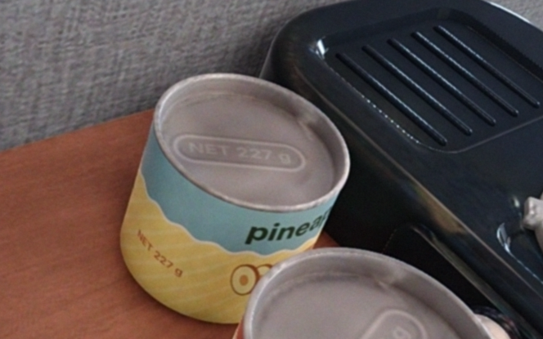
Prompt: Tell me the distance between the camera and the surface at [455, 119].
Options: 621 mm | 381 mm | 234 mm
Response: 381 mm

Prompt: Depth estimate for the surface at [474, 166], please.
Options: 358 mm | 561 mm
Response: 358 mm

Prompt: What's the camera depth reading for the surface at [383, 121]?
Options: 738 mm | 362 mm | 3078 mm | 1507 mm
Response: 362 mm

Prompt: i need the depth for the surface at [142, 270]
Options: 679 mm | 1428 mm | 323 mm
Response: 323 mm

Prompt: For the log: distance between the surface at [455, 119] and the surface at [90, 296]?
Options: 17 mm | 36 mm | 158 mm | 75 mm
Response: 158 mm

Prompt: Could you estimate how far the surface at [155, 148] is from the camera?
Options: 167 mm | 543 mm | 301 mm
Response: 301 mm

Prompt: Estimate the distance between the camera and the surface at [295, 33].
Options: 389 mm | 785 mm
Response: 389 mm

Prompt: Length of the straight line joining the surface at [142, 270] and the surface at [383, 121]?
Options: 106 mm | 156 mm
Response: 106 mm

